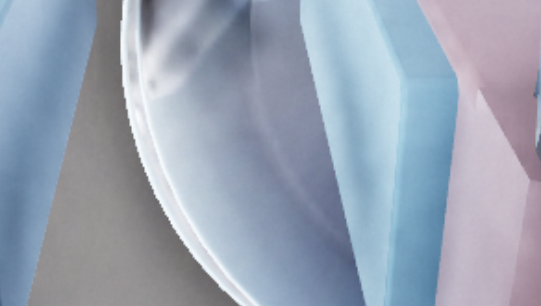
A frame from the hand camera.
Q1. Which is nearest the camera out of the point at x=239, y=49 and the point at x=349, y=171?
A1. The point at x=349, y=171.

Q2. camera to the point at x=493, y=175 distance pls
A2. Approximately 4.8 centimetres.

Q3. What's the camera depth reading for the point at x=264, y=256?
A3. Approximately 11.0 centimetres.

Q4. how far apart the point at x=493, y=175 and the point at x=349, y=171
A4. Approximately 2.8 centimetres.

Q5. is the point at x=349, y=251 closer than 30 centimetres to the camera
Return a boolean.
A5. True

